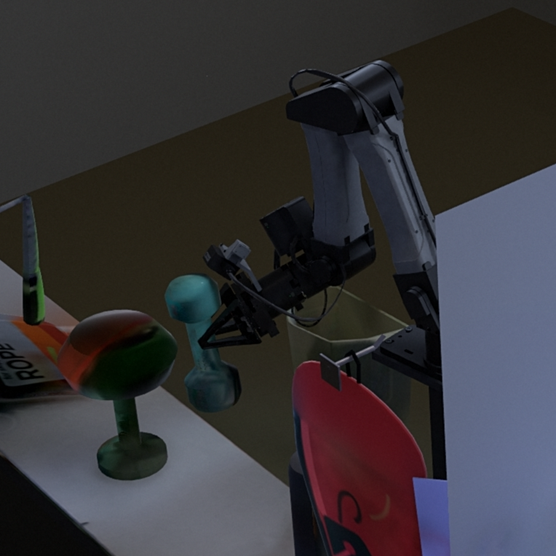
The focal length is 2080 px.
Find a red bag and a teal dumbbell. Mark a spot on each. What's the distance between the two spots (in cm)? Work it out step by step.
Red bag: pixel (341, 437), depth ≈ 188.7 cm
Teal dumbbell: pixel (185, 300), depth ≈ 276.7 cm
Difference across the image ≈ 22.2 cm
Depth difference = 276.7 - 188.7 = 88.0 cm
Total distance = √(difference across the image² + depth difference²) = √(22.2² + 88.0²) = 90.8 cm
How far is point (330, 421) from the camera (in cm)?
189.4
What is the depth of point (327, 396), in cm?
188.5
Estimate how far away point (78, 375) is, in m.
2.505
